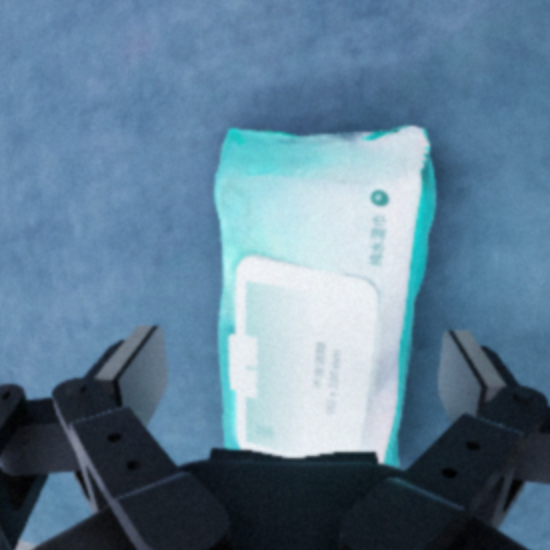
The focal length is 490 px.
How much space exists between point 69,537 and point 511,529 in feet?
0.942

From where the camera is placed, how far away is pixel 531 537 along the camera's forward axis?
9.88 inches

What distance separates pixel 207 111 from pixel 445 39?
12.1 cm

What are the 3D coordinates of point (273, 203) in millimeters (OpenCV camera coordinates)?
(-1, -29, 196)

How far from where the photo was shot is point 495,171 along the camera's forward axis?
0.204 meters

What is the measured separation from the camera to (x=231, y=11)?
219mm

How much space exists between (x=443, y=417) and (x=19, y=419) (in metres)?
0.215

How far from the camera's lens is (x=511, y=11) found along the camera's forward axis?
180 millimetres

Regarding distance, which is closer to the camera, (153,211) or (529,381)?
(529,381)

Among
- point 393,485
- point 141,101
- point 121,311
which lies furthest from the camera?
point 121,311

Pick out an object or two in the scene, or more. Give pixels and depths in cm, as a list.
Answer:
- wipes [349, 305]: 18.6 cm

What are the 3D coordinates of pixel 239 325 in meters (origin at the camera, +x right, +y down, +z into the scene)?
(-0.016, 0.022, 0.215)

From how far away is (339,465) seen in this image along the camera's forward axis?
8.2 cm

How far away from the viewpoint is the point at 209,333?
0.274 metres

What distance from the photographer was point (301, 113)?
0.224 meters

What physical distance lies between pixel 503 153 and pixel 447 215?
0.129 ft

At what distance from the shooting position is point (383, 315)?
0.615ft

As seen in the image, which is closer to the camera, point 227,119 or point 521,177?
point 521,177
